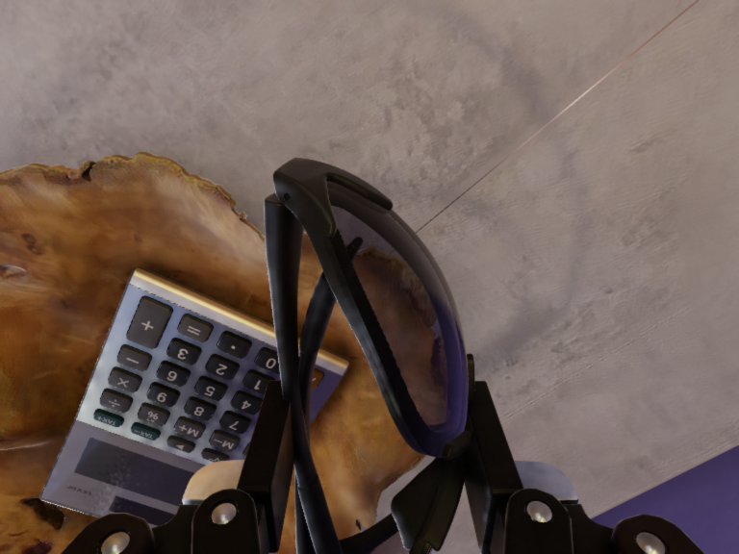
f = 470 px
(1) How far are the gripper fingertips from point x=636, y=10 (mm)?
Solution: 170
(2) how far in front of the tool tip is point x=689, y=126, along the approach
In mm, please.
Solution: 91
(3) Work out how far the gripper fingertips are from point x=393, y=114. In mm, please.
Solution: 116
(4) You're trying to reach point x=689, y=126. Move left or right?
Solution: right
